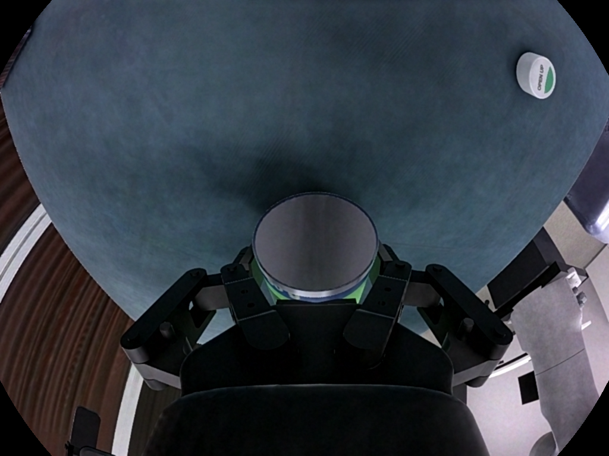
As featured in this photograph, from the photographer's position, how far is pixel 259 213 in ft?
0.64

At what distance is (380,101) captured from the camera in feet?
0.40

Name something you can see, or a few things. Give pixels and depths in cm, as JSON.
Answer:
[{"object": "small white cylinder", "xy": [529, 86], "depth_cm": 8.0}]

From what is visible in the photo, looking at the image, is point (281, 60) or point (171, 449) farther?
point (281, 60)

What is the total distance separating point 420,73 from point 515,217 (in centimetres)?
18.2

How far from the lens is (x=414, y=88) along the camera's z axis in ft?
0.37

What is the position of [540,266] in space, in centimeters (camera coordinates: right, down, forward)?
(39.4, 6.5, 24.5)

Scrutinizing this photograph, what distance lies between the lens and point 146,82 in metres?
0.11

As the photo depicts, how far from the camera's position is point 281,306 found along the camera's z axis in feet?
0.27

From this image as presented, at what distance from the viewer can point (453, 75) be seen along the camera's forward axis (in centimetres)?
10.1

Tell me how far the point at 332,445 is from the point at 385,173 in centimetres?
16.3

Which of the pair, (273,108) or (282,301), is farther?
(273,108)

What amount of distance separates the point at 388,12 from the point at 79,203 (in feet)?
1.18

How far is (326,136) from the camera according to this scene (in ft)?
0.47

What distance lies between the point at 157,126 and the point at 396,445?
0.20m

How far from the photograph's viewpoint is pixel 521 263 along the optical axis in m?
0.29

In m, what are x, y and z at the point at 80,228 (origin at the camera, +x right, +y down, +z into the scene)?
(-0.331, 0.001, 0.235)

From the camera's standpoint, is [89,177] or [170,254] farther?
[170,254]
